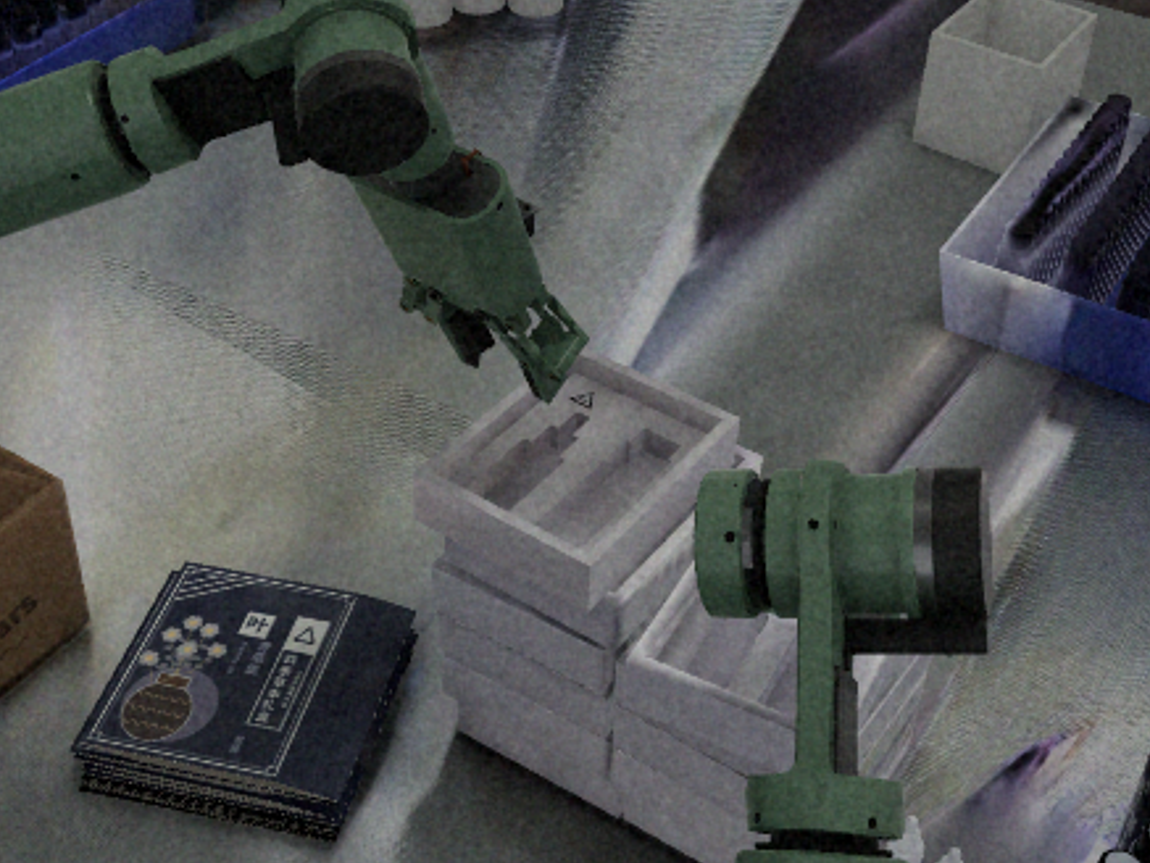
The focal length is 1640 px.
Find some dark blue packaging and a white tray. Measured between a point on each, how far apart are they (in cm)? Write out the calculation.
Dark blue packaging: pixel (301, 693), depth: about 110.8 cm
White tray: pixel (609, 477), depth: about 107.2 cm
Offset across the image: about 25.6 cm
Depth offset = 110.8 - 107.2 = 3.6 cm
Total distance = sqrt(offset across the image^2 + depth offset^2) = sqrt(25.6^2 + 3.6^2) = 25.9 cm
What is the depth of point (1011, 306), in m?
1.505
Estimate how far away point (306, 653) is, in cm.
113.6
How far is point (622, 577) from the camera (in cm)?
102.6
